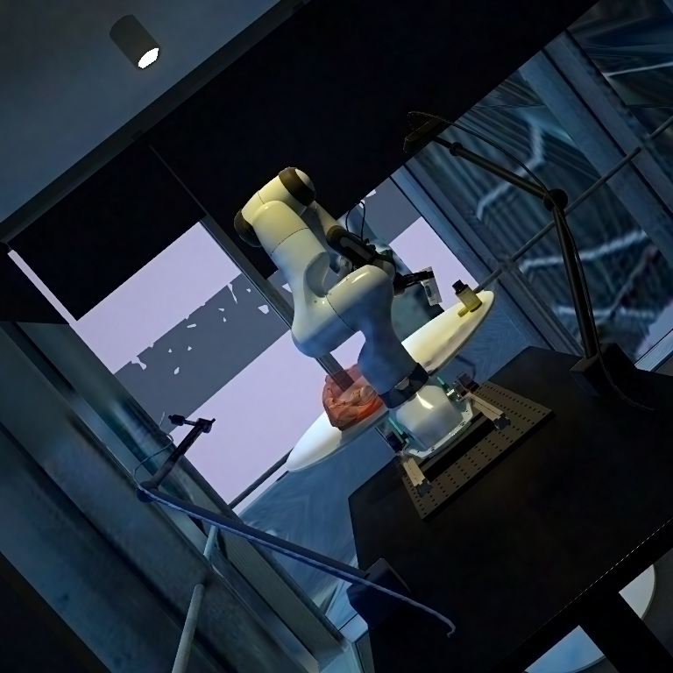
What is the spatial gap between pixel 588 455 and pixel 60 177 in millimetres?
2847

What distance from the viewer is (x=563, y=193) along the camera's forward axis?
1.300 metres

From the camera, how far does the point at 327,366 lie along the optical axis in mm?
3239

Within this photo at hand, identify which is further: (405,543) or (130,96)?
(130,96)

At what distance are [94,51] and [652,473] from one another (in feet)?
7.767

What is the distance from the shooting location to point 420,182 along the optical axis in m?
3.461

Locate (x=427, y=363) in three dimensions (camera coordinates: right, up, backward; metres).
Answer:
(0.268, -0.079, -1.954)

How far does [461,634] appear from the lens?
0.823 metres

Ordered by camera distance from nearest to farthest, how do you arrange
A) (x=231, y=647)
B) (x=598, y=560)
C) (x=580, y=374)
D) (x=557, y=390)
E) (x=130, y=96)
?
(x=598, y=560)
(x=580, y=374)
(x=557, y=390)
(x=231, y=647)
(x=130, y=96)

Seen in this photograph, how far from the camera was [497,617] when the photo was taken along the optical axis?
2.626 feet

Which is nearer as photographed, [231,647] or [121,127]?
[231,647]

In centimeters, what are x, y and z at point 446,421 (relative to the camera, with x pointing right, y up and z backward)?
(22.4, -17.2, -134.7)

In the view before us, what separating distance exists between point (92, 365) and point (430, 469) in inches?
86.82

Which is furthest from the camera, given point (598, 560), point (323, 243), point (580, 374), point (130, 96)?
point (130, 96)

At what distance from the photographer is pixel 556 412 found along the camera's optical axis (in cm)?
119.6

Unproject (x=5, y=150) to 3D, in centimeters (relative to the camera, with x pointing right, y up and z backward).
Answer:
(-127.8, 71.9, -255.1)

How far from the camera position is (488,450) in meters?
1.232

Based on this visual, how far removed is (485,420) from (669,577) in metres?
1.283

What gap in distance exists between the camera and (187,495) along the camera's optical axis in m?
3.180

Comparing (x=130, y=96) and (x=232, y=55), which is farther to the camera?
(x=232, y=55)

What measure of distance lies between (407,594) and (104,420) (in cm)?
251.9

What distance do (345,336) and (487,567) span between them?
2.092 feet

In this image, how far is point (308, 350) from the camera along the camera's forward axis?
4.705ft
